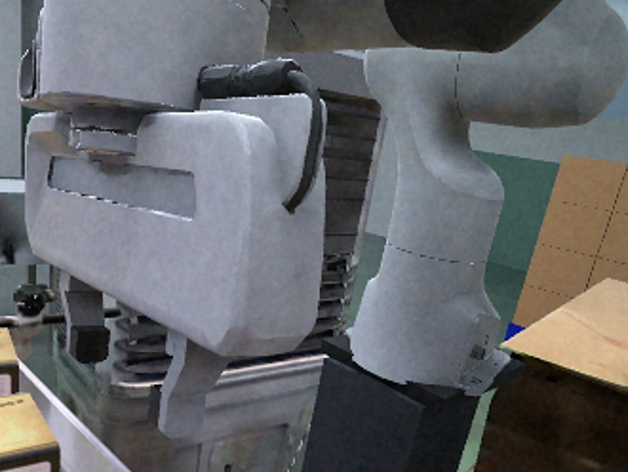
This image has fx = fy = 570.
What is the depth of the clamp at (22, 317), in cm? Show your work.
True span: about 5.1 cm
Opposite edges: (13, 294), (31, 336)
Apparent span = sqrt((31 - 13)^2 + (336 - 294)^2) = 46 px
Distance from the camera = focal length * true span / apparent span = 570 * 5.1 / 46 = 63.2 cm
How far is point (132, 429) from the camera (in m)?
1.246
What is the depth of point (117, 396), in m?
1.193
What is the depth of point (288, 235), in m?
0.174
